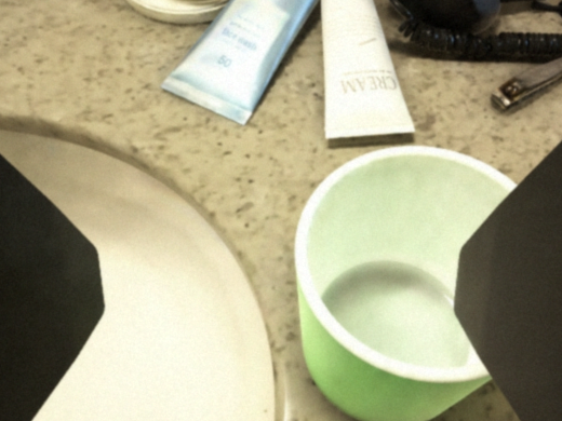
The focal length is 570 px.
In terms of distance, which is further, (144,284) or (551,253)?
(144,284)

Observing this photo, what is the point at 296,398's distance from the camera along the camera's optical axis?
226mm

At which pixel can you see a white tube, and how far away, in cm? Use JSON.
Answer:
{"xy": [355, 110], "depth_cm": 28.9}

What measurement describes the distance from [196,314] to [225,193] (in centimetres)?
10.2

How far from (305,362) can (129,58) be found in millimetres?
202

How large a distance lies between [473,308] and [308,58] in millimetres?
262

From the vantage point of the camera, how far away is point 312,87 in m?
0.313

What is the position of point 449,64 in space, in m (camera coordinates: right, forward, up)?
(0.095, 0.321, 0.083)

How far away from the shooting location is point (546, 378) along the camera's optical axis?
0.063m

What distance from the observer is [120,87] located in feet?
1.035

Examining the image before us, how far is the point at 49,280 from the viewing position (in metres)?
0.074

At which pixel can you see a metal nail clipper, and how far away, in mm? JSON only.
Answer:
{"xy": [516, 90], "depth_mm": 298}

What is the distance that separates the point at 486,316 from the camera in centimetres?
7.9

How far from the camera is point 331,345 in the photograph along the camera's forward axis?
160 mm

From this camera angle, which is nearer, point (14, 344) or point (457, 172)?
point (14, 344)

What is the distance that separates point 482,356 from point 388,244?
14.9 centimetres

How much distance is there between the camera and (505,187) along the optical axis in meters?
0.175

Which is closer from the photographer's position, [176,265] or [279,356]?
[279,356]

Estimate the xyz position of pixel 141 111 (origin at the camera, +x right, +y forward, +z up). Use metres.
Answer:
(-0.075, 0.306, 0.053)

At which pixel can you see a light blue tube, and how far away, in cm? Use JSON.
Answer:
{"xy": [277, 13], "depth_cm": 31.7}
